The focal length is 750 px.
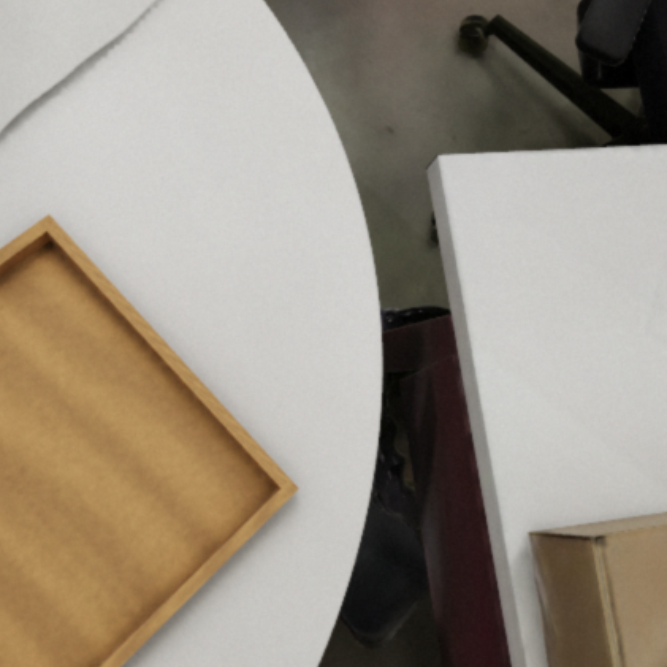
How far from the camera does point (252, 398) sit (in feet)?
1.627

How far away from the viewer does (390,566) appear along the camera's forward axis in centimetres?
98.9

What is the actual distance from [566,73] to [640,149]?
0.849 meters

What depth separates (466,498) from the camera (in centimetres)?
57.6

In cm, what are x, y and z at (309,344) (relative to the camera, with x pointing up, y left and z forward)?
(-0.7, 1.6, 51.3)

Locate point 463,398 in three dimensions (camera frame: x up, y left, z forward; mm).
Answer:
(-49, -99, 572)

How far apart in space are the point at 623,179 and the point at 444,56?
3.176 feet

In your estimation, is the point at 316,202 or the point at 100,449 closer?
the point at 100,449

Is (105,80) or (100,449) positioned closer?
(100,449)

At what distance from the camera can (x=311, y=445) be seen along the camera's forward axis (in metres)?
0.498

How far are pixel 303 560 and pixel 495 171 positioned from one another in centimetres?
32.0

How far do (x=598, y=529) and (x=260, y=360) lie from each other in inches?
9.52

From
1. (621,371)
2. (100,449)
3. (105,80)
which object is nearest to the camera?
(100,449)

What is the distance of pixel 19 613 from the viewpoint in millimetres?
433

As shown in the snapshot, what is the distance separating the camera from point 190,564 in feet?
1.504

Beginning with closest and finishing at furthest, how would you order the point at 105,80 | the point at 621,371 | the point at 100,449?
the point at 100,449
the point at 105,80
the point at 621,371

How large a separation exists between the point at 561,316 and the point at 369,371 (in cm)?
15.9

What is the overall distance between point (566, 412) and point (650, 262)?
0.148 metres

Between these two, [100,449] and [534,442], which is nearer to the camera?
[100,449]

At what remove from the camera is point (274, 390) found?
0.500 m

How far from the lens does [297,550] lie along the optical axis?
48.2cm

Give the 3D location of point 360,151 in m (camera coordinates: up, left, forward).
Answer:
(0.340, -0.051, 1.385)

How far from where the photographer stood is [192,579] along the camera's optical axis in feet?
1.447
